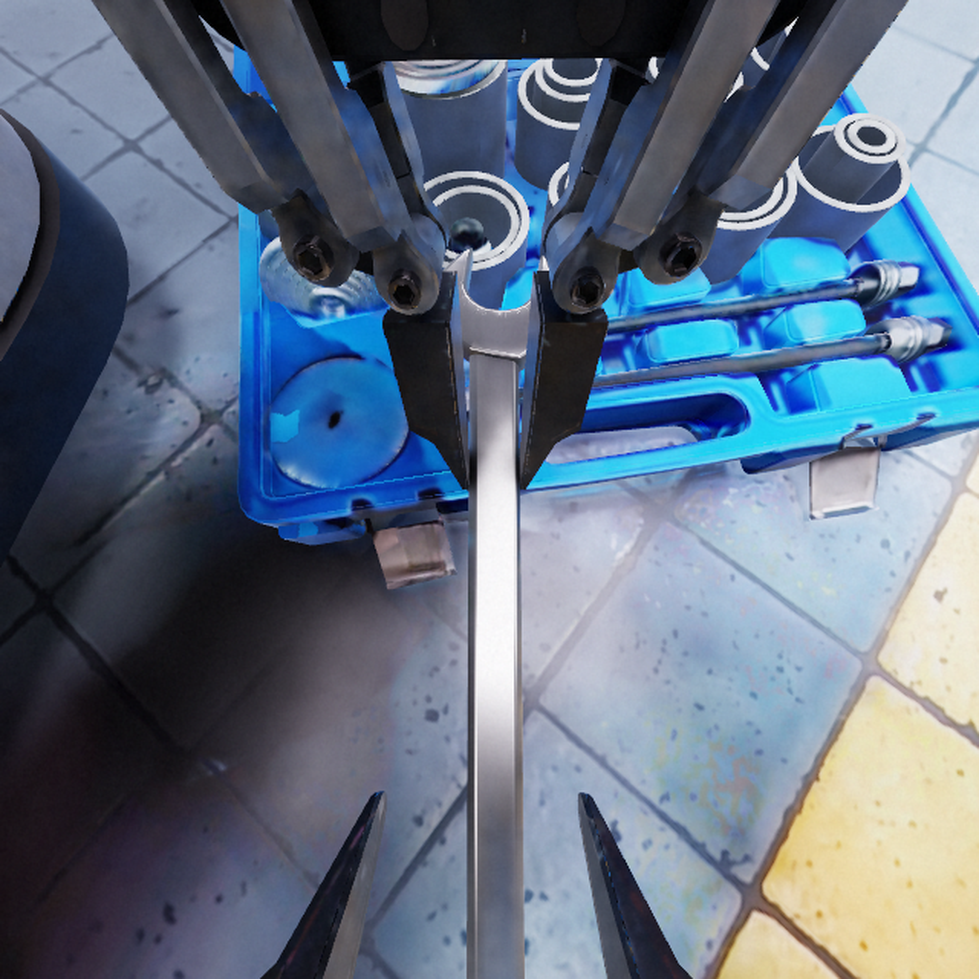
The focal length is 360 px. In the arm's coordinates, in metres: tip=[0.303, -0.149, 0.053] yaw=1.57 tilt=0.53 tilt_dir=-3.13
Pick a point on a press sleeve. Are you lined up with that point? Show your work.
Press sleeve: at (843, 169)
Spot straight below the gripper: (482, 781)
Error right in the image ≈ 0.235 m
Error up in the image ≈ 0.312 m
Image right, in the arm's axes = (cos(yaw), sin(yaw)) = (cos(1.57), sin(1.57)) = (0.001, 1.000)
Image up, in the arm's axes = (-sin(yaw), cos(yaw)) = (-1.000, 0.001)
Move = error right × image right + error up × image up = 0.235 × (0.001, 1.000) + 0.312 × (-1.000, 0.001) = (-0.312, 0.235) m
New position = tip + move = (0.303, -0.149) + (-0.312, 0.235) = (-0.009, 0.086) m
Length of the move = √((-0.312)² + 0.235²) = 0.391 m
Lined up (within 0.02 m)? 0.391 ≥ 0.02, so no
